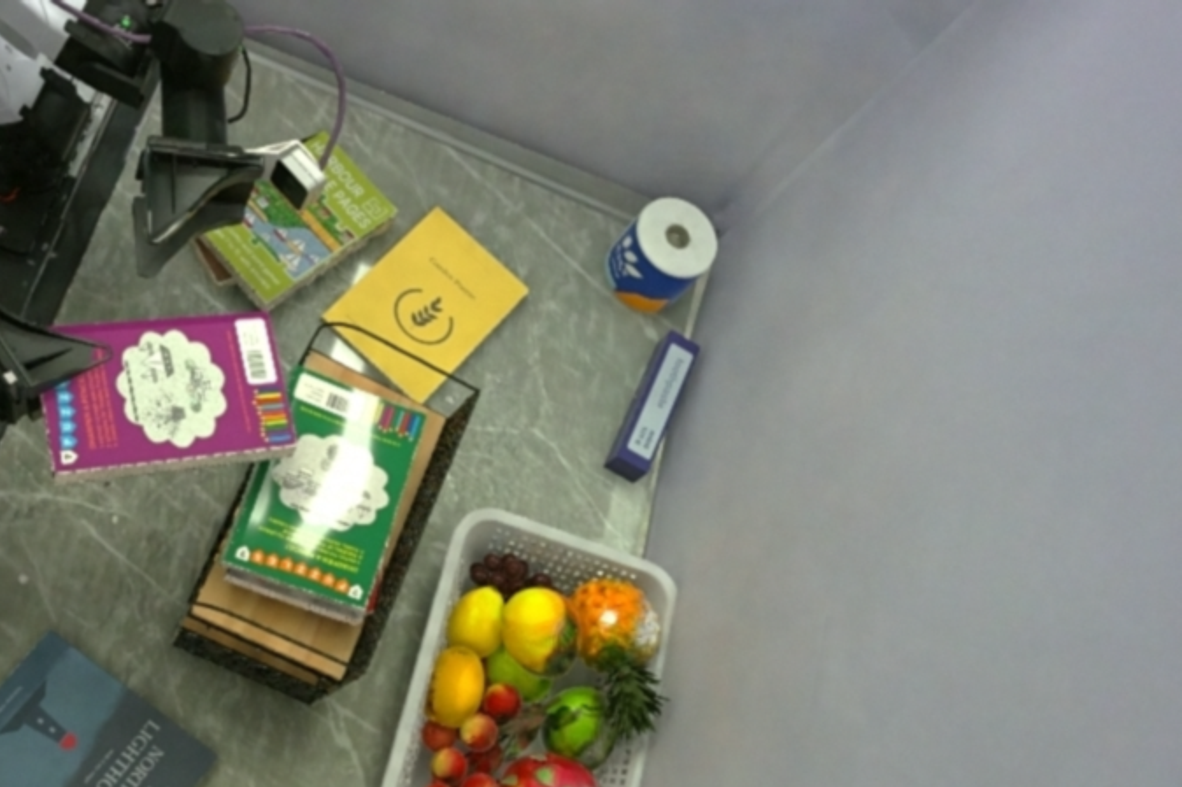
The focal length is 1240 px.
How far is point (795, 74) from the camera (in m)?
1.32
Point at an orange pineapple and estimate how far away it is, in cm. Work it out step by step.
Position in the image: (605, 631)
Opposite edges: (609, 578), (633, 732)
Apparent span = sqrt((633 - 609)^2 + (732 - 578)^2) = 156 px
Actual span ≈ 16.7 cm
Depth = focal length * actual span / apparent span = 1240 * 16.7 / 156 = 132.7 cm
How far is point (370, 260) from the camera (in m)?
1.46
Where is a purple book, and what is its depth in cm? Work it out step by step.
Position in the image: (165, 407)
Opposite edges: (42, 407), (282, 379)
Apparent span = sqrt((282 - 42)^2 + (407 - 379)^2) = 242 px
Actual span ≈ 19.8 cm
Depth = focal length * actual span / apparent span = 1240 * 19.8 / 242 = 101.5 cm
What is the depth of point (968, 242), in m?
1.01
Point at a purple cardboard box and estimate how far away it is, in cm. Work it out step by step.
Position in the image: (672, 377)
Opposite edges: (622, 476), (683, 336)
Apparent span = sqrt((683 - 622)^2 + (476 - 336)^2) = 153 px
Actual span ≈ 19.4 cm
Depth = focal length * actual span / apparent span = 1240 * 19.4 / 153 = 157.2 cm
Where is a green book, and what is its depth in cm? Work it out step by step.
Position in the image: (330, 493)
Opposite edges: (290, 588), (363, 391)
Apparent span = sqrt((363 - 290)^2 + (588 - 391)^2) = 210 px
Actual span ≈ 20.0 cm
Depth = focal length * actual span / apparent span = 1240 * 20.0 / 210 = 118.1 cm
